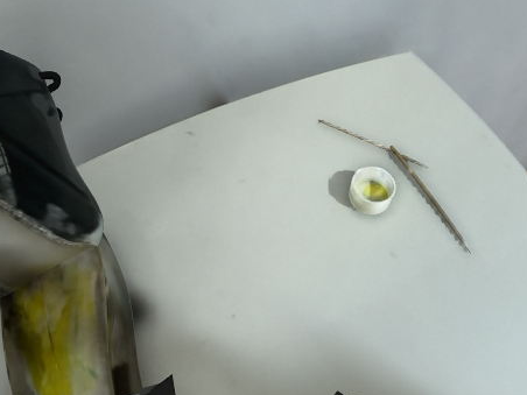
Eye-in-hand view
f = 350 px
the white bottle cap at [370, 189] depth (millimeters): 253
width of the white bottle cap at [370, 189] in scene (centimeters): 3.0
